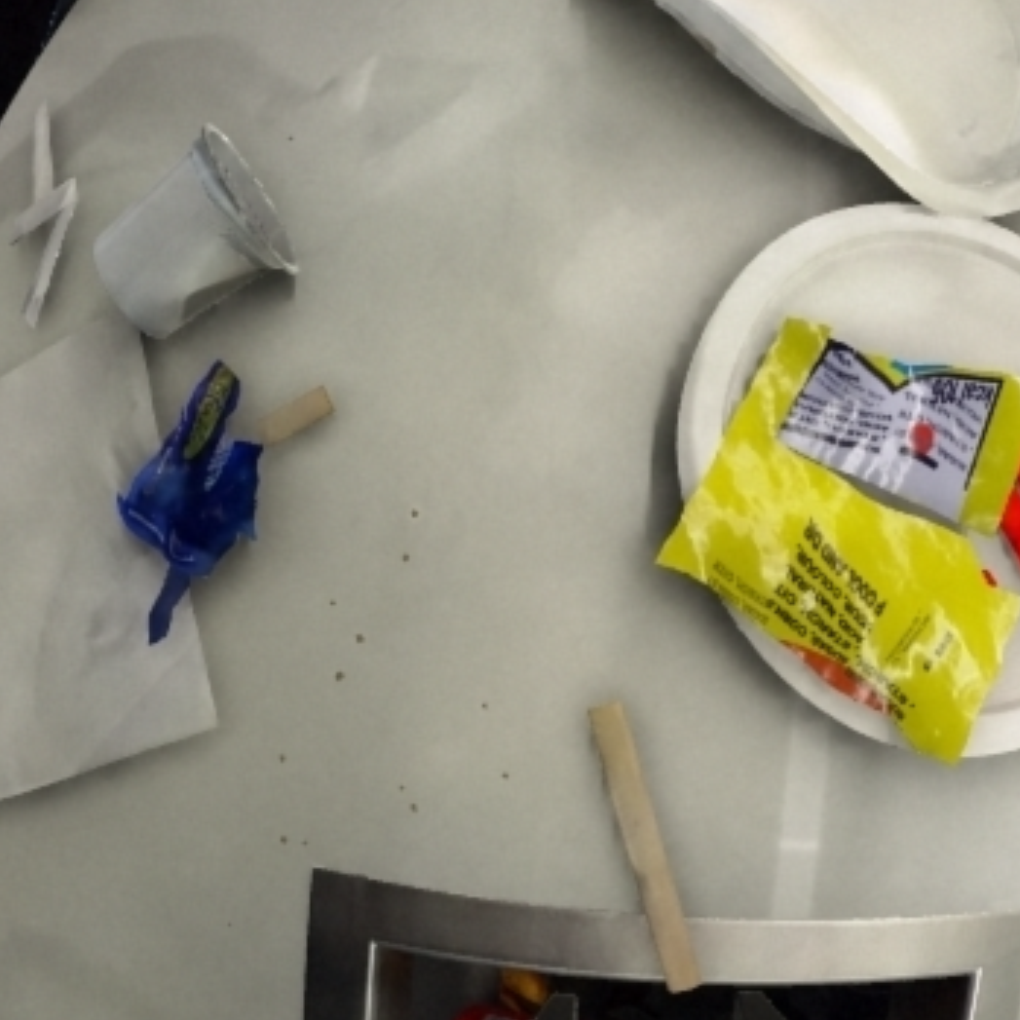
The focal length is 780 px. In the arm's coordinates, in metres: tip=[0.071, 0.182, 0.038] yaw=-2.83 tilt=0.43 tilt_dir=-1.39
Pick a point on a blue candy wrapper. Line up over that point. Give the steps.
Blue candy wrapper: at (176, 483)
Going straight down, the gripper lands at: (634, 934)
Gap right in the picture ≈ -0.116 m
Gap up in the picture ≈ 0.106 m
Picture right, in the arm's axes = (cos(yaw), sin(yaw)) = (cos(-2.83), sin(-2.83)) = (-0.952, -0.307)
Picture up, in the arm's axes = (-sin(yaw), cos(yaw)) = (0.307, -0.952)
Move = gap right · picture right + gap up · picture up = -0.116 · (-0.952, -0.307) + 0.106 · (0.307, -0.952) = (0.143, -0.065) m
Goal = tip + move = (0.071, 0.182) + (0.143, -0.065) = (0.214, 0.117) m
Length of the move = √(0.143² + (-0.065)²) = 0.157 m
Lined up before moving (within 0.02 m)? 0.157 ≥ 0.02, so no
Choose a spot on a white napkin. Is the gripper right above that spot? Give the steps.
White napkin: at (4, 688)
Going straight down, the gripper lands at: (634, 934)
Gap right in the picture ≈ -0.173 m
Gap up in the picture ≈ 0.047 m
Picture right, in the arm's axes = (cos(yaw), sin(yaw)) = (cos(-2.83), sin(-2.83)) = (-0.952, -0.307)
Picture up, in the arm's axes = (-sin(yaw), cos(yaw)) = (0.307, -0.952)
Move = gap right · picture right + gap up · picture up = -0.173 · (-0.952, -0.307) + 0.047 · (0.307, -0.952) = (0.179, 0.008) m
Goal = tip + move = (0.071, 0.182) + (0.179, 0.008) = (0.250, 0.190) m
Length of the move = √(0.179² + 0.008²) = 0.179 m
Lined up (within 0.02 m)? 0.179 ≥ 0.02, so no
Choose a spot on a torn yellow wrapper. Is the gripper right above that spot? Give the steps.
Torn yellow wrapper: at (860, 588)
Going straight down, the gripper lands at: (634, 934)
Gap right in the picture ≈ 0.048 m
Gap up in the picture ≈ 0.081 m
Picture right, in the arm's axes = (cos(yaw), sin(yaw)) = (cos(-2.83), sin(-2.83)) = (-0.952, -0.307)
Picture up, in the arm's axes = (-sin(yaw), cos(yaw)) = (0.307, -0.952)
Move = gap right · picture right + gap up · picture up = 0.048 · (-0.952, -0.307) + 0.081 · (0.307, -0.952) = (-0.021, -0.092) m
Goal = tip + move = (0.071, 0.182) + (-0.021, -0.092) = (0.050, 0.090) m
Length of the move = √((-0.021)² + (-0.092)²) = 0.094 m
Lined up (within 0.02 m)? 0.094 ≥ 0.02, so no
